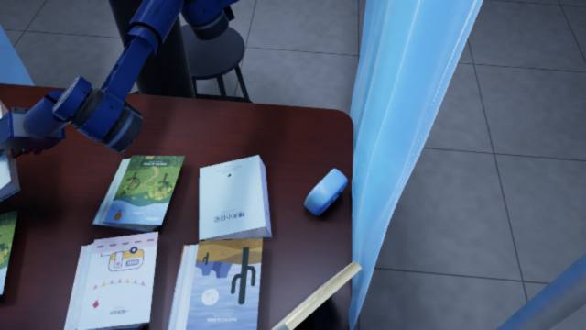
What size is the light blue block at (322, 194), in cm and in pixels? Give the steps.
Real size ≈ 10.1 cm
Edges: (308, 209), (343, 175)
Apparent size = √((343 − 308)² + (209 − 175)²) = 49 px
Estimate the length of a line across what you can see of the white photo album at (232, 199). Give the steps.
Real size ≈ 14.5 cm
Edges: (199, 202), (268, 196)
Apparent size = √((268 − 199)² + (202 − 196)²) = 69 px
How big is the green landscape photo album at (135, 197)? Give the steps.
Real size ≈ 17.4 cm
Edges: (125, 229), (150, 155)
Apparent size = √((150 − 125)² + (229 − 155)²) = 78 px
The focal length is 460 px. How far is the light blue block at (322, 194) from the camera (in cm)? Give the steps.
Distance from the camera = focal length × real size ÷ apparent size = 460 × 10.1 ÷ 49 = 94.8 cm
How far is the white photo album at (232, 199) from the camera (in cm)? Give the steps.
Distance from the camera = focal length × real size ÷ apparent size = 460 × 14.5 ÷ 69 = 96.7 cm
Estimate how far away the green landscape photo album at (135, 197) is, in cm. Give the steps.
Distance from the camera = focal length × real size ÷ apparent size = 460 × 17.4 ÷ 78 = 102.6 cm
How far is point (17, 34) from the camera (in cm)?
248.0
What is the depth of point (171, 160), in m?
1.02
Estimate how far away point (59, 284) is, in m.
0.88
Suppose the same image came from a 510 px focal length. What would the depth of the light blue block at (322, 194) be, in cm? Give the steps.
Distance from the camera = focal length × real size ÷ apparent size = 510 × 10.1 ÷ 49 = 105.1 cm
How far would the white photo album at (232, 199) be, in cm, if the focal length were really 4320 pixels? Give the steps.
Distance from the camera = focal length × real size ÷ apparent size = 4320 × 14.5 ÷ 69 = 907.8 cm
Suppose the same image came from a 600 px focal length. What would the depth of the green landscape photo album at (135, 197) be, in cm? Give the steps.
Distance from the camera = focal length × real size ÷ apparent size = 600 × 17.4 ÷ 78 = 133.8 cm
